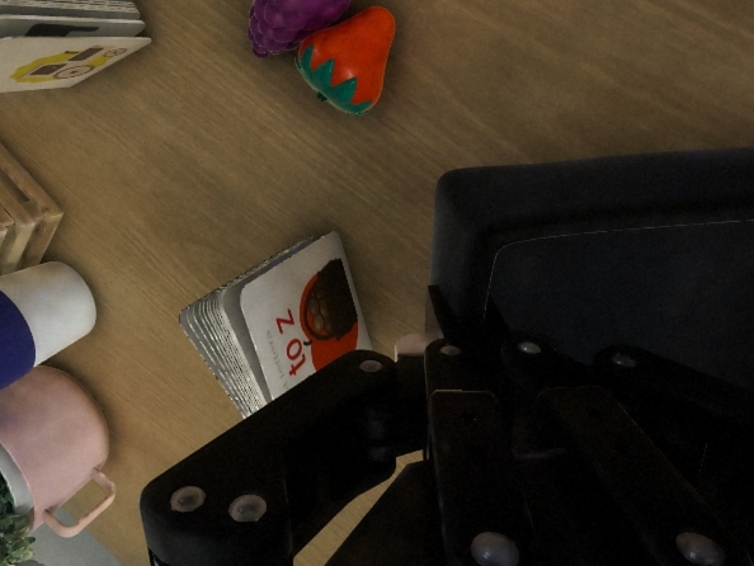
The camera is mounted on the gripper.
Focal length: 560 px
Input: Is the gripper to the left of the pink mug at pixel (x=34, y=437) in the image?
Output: nope
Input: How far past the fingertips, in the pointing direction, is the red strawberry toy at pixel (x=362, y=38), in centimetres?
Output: 12.5 cm
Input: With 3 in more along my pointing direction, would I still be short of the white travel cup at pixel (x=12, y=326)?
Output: yep
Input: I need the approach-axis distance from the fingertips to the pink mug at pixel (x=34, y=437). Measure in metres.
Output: 0.203 m
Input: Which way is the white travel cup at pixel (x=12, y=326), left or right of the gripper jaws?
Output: left
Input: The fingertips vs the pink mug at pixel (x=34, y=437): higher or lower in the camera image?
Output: higher
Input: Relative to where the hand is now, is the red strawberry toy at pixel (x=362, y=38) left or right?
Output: left
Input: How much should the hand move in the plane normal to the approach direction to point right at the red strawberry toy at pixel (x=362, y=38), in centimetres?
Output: 2.7 cm to the left, 8.1 cm up
